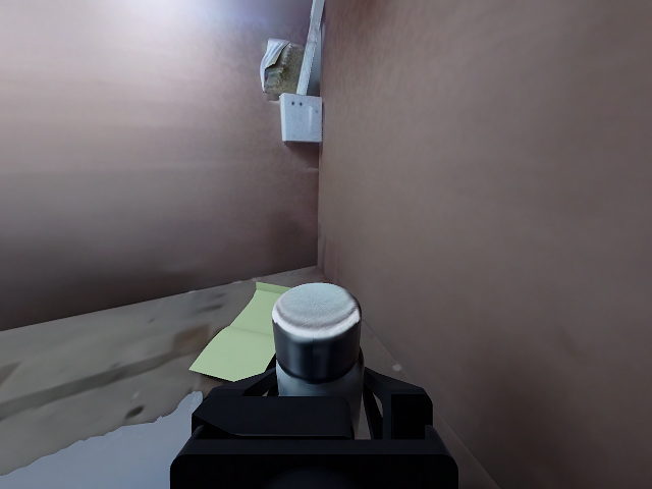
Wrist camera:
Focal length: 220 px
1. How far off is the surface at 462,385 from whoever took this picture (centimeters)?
26.2cm
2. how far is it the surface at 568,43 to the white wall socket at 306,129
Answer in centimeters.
40.6cm
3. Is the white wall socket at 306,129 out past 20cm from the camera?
yes
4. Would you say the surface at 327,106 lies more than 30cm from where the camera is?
yes
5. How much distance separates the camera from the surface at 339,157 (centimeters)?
44.9cm
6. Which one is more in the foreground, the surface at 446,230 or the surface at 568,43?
the surface at 568,43
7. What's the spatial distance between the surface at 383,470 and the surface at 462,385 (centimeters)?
25.0cm
